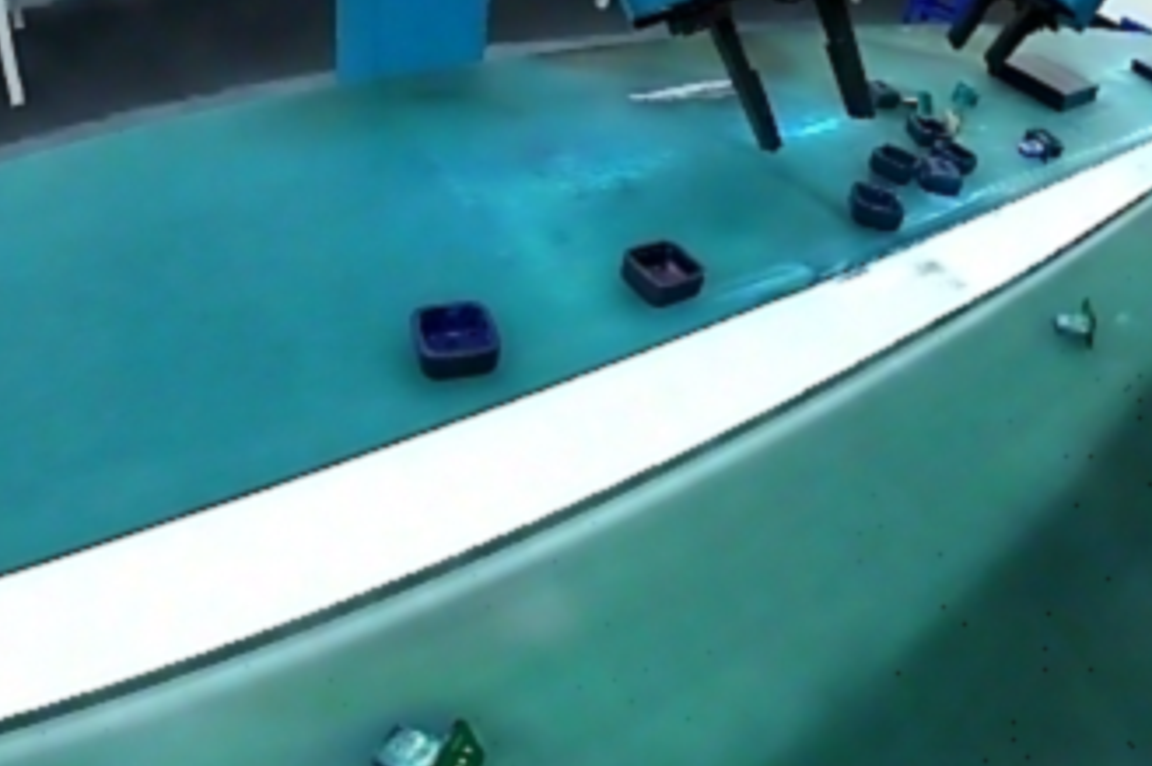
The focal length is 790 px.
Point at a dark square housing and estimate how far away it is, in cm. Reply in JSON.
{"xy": [439, 330], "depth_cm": 31.1}
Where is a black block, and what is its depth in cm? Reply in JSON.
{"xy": [1045, 85], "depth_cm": 65.8}
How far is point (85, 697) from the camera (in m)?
0.186
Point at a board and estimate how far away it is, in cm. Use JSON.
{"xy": [425, 753], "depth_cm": 18.1}
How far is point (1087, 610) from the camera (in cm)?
22.3
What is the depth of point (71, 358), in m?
0.292
